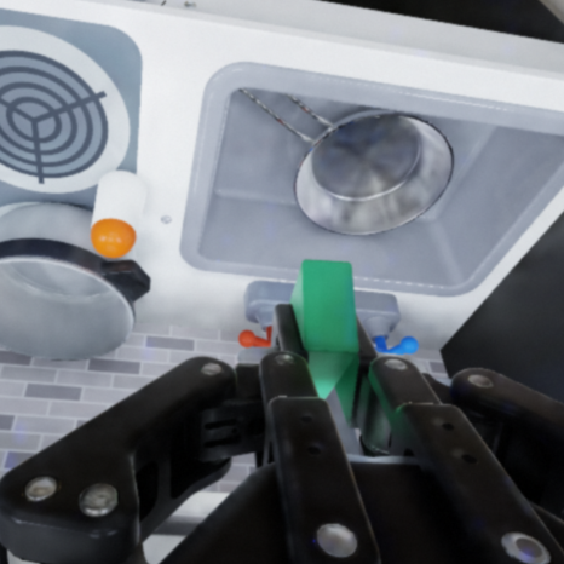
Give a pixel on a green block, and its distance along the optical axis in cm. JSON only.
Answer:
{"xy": [311, 299], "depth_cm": 14.6}

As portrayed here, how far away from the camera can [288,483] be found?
0.273 feet

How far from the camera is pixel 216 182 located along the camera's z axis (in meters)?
0.438

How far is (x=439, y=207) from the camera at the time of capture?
19.07 inches

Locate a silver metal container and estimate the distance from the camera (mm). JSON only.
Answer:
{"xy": [343, 189], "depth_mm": 457}

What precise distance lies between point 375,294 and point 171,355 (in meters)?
0.188

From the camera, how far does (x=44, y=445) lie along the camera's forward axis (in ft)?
1.249

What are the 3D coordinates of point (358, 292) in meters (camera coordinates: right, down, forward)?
(0.064, 0.008, 0.456)

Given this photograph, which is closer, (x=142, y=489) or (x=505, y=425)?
(x=142, y=489)

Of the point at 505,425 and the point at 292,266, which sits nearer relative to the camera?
the point at 505,425

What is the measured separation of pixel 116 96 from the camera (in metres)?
0.293

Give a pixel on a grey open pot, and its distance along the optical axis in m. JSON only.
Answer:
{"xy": [45, 272], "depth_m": 0.404}

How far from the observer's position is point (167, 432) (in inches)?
4.08

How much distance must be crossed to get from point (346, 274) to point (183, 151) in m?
0.212

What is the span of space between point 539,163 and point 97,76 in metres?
0.303

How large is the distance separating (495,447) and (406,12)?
69.9 centimetres

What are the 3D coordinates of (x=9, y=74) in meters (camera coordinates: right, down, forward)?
(-0.158, -0.120, 0.275)

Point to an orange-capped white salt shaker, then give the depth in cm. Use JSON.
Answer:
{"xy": [119, 234], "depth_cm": 30.4}

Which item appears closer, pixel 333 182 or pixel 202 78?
pixel 202 78

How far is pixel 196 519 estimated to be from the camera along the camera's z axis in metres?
0.266

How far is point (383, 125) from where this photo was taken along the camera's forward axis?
1.341 ft
